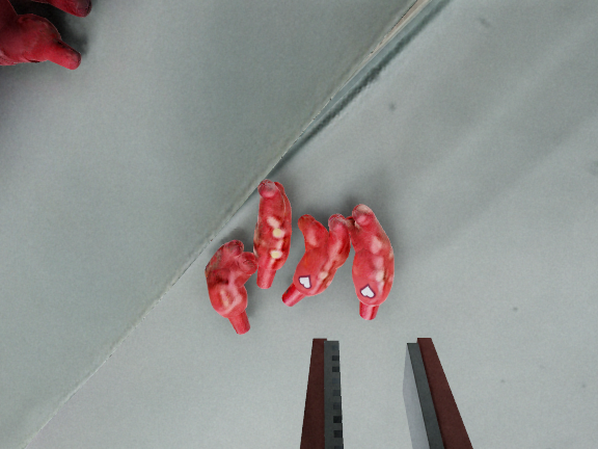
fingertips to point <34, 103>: Left: 11.3 centimeters / up: 5.5 centimeters / forward: 7.0 centimeters.
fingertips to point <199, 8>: Left: 4.9 centimeters / up: 8.8 centimeters / forward: 5.4 centimeters.
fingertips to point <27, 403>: Left: 14.6 centimeters / down: 7.9 centimeters / forward: 6.3 centimeters.
